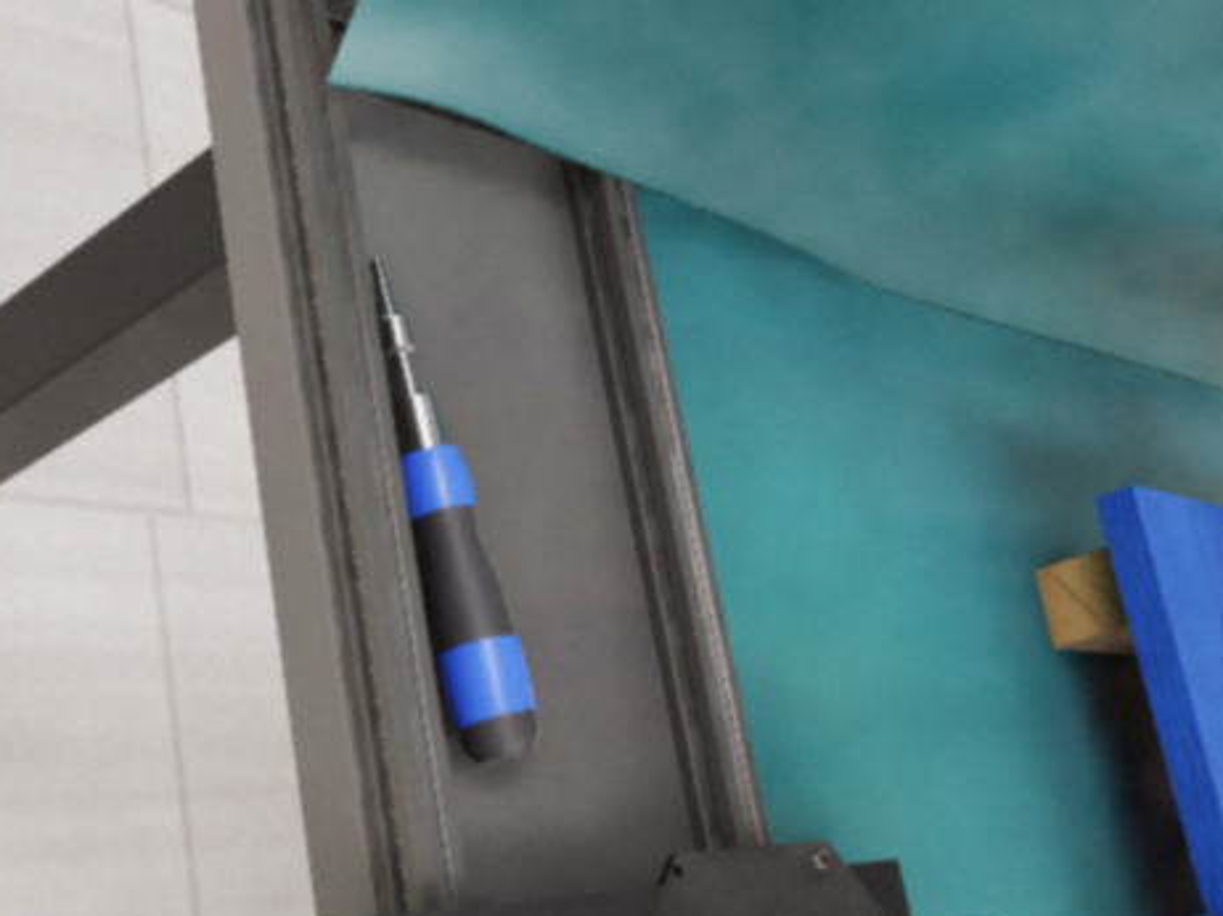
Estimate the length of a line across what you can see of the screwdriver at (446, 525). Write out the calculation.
Physical size ≈ 17.4 cm
Endpoints: (380, 259), (505, 759)
Size in the image = sqrt((505 - 380)^2 + (759 - 259)^2) = 515 px
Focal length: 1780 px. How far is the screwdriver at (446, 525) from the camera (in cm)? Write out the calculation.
Distance from the camera = focal length * physical size / size in the image = 1780 * 17.4 / 515 = 60.1 cm
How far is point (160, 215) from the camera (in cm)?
71.8
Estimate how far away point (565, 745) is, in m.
0.61
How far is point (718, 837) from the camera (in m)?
0.64
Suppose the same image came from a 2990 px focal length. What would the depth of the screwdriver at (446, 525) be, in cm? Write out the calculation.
Distance from the camera = focal length * physical size / size in the image = 2990 * 17.4 / 515 = 101.0 cm
